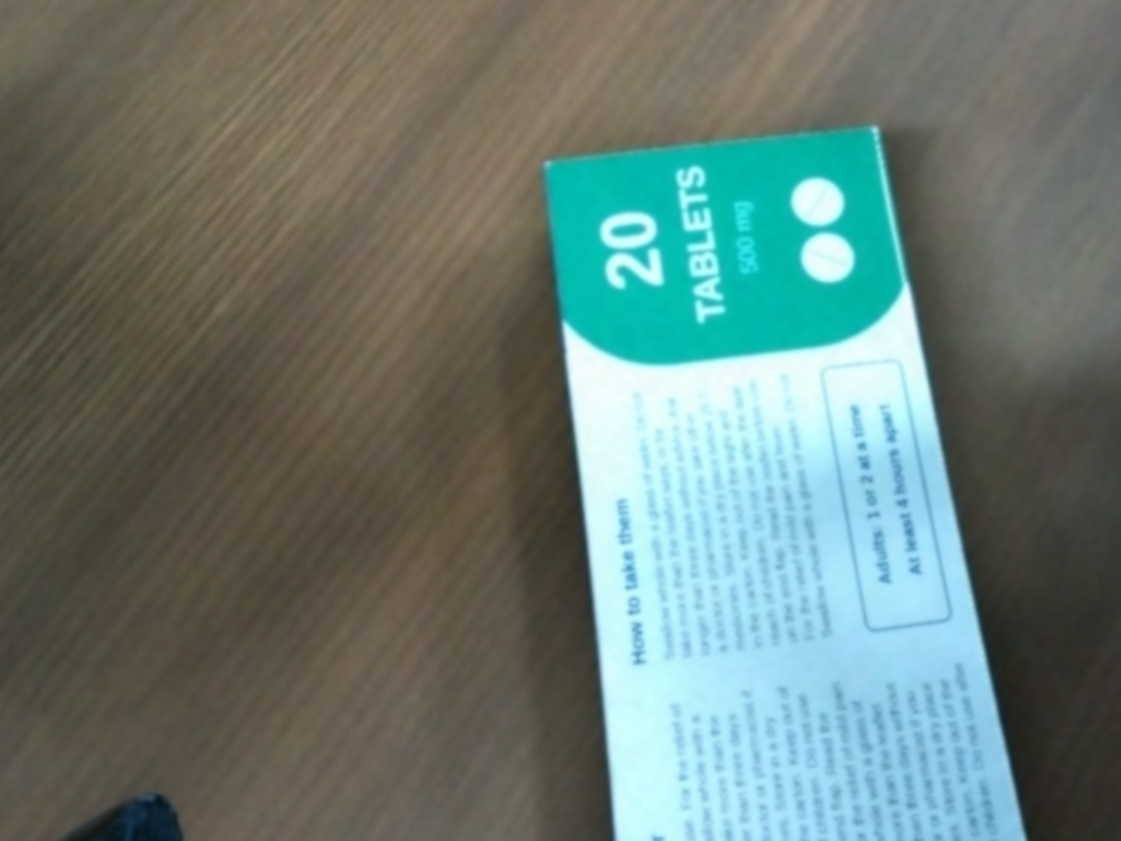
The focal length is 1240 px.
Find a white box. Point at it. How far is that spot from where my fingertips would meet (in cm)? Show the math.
Where the fingertips would meet: pixel (700, 824), depth ~ 9.5 cm
White box: pixel (754, 403), depth ~ 17.1 cm
Ahead = object depth - fingertip depth = 17.1 - 9.5 = 7.6 cm
Right of the fingertips ~ 0.5 cm
Down from the fingertips ~ -2.6 cm
Total distance = sqrt(ahead**2 + right**2 + down**2) = sqrt(7.6**2 + 0.5**2 + (-2.6)**2) = 8.0 cm
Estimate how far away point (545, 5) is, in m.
0.22
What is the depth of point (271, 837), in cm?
17.2
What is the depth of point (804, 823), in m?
0.15
